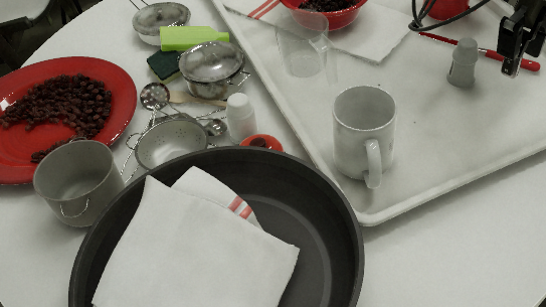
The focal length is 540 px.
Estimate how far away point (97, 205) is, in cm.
65.2
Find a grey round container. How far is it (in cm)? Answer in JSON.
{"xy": [68, 177], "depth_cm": 71.3}
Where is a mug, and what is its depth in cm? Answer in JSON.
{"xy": [360, 115], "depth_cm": 72.9}
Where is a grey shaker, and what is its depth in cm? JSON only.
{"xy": [462, 67], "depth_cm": 79.9}
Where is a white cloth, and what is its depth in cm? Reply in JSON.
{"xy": [171, 262], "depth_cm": 53.4}
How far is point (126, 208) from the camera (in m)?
0.65
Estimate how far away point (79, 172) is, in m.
0.72
